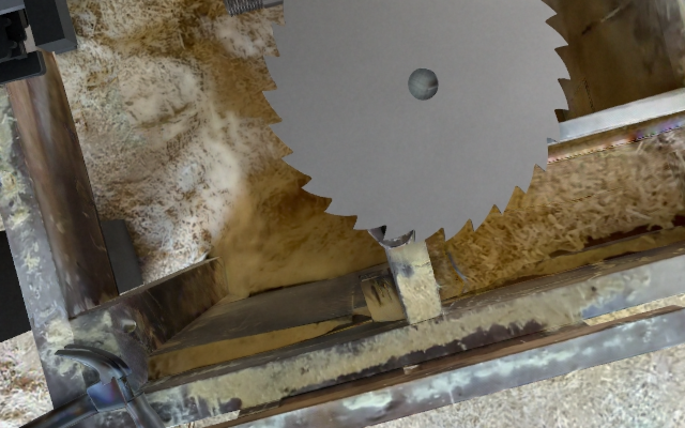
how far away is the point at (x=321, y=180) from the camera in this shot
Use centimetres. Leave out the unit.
62.2

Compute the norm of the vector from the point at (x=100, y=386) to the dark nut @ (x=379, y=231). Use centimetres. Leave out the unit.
32.1

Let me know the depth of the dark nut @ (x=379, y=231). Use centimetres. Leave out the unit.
64.6

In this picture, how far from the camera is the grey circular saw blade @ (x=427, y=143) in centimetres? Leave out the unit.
63.9

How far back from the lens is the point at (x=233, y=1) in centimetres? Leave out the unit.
65.2

